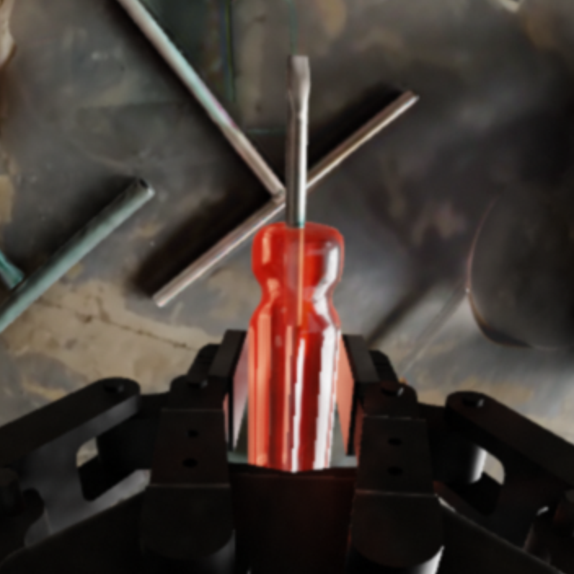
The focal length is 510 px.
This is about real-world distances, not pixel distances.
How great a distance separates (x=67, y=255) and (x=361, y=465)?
0.746 ft

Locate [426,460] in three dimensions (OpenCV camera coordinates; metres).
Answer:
(0.023, 0.029, 0.079)

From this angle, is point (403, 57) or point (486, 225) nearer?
point (403, 57)

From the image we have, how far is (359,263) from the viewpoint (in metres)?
0.30

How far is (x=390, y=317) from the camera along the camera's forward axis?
12.63 inches

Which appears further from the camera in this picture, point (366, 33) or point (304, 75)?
point (366, 33)

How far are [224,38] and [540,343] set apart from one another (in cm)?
30.7

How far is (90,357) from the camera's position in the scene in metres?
0.29

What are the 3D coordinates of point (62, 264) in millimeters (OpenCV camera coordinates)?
(-123, -10, 260)

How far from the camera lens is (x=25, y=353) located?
0.941ft

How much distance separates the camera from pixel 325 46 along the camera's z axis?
0.26 meters

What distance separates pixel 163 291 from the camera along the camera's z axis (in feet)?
0.92

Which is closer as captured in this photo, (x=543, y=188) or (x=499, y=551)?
(x=499, y=551)

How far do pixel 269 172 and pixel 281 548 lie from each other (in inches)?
8.86

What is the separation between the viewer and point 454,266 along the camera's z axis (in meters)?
0.32

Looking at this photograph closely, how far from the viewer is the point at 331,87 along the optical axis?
0.872 feet
